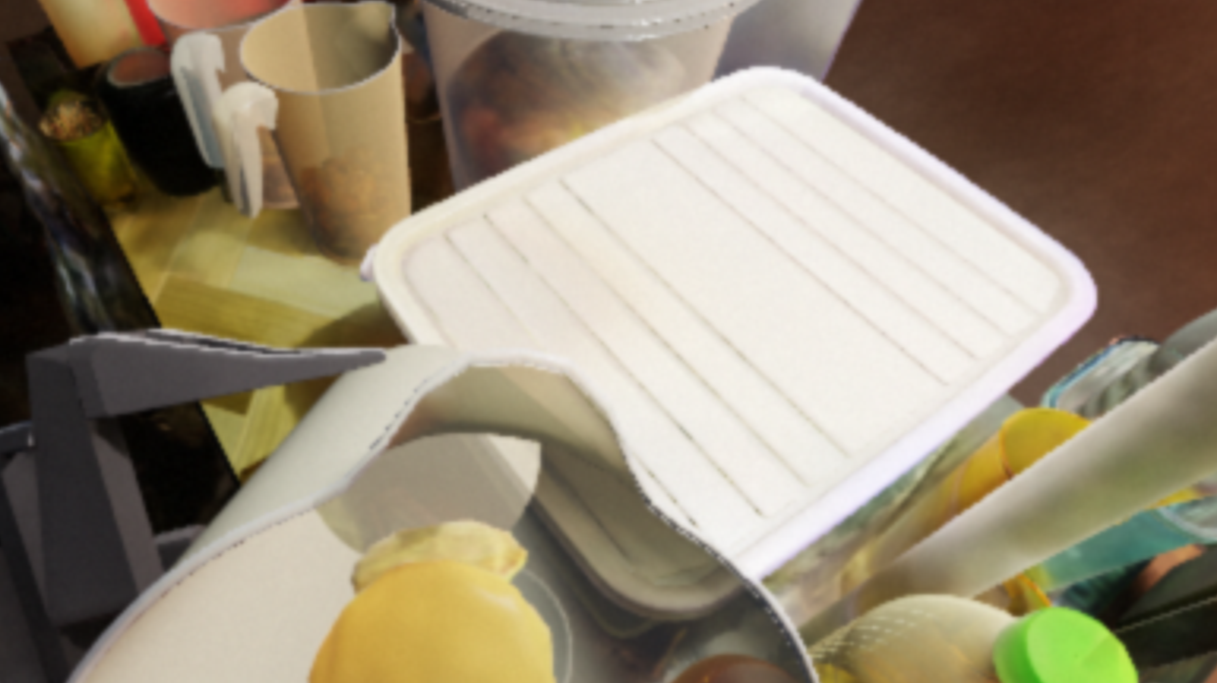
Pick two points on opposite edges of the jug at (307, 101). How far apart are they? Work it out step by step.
Real span: about 18.2 cm
Edges: (301, 3), (317, 249)
Span in pixels = sqrt((317 - 301)^2 + (249 - 3)^2) = 247 px
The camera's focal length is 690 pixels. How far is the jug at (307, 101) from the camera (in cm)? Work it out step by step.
Distance = focal length * real span / span in pixels = 690 * 18.2 / 247 = 50.8 cm
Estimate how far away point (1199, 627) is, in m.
0.380
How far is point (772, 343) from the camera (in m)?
0.394
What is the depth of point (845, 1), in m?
0.495
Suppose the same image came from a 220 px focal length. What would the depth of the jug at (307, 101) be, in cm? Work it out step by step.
Distance = focal length * real span / span in pixels = 220 * 18.2 / 247 = 16.2 cm
